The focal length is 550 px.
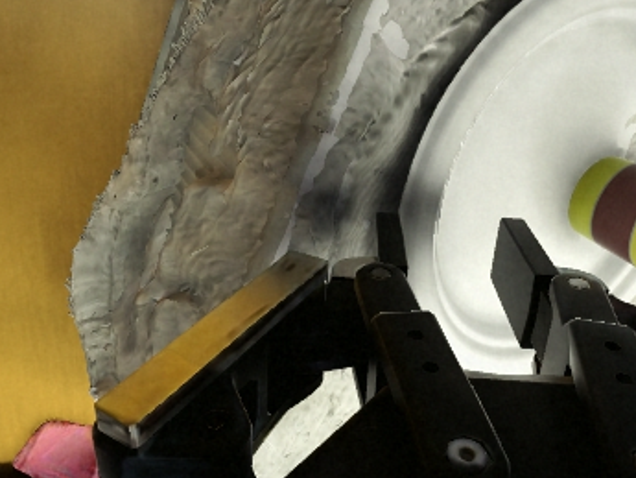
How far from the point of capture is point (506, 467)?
0.074m

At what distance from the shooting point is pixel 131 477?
3.23 inches

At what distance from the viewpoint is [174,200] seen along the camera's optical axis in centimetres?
24.5

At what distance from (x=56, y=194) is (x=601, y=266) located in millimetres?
278

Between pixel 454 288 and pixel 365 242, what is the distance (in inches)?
2.09

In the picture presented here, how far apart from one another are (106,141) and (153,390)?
237 mm

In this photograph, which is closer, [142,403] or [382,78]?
[142,403]

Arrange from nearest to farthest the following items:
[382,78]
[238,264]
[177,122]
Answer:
[382,78], [238,264], [177,122]

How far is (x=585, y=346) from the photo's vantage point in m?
0.097

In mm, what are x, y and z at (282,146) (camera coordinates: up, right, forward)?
(29, -11, 170)

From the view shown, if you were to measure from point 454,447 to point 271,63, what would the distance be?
13.9cm

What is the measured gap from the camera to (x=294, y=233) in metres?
0.172

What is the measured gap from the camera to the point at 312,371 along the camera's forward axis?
0.128 meters

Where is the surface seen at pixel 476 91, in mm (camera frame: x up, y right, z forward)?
(45, 49, 167)

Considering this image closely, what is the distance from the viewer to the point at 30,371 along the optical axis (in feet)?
1.097

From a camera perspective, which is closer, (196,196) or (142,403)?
(142,403)

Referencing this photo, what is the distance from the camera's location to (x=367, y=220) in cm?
19.0
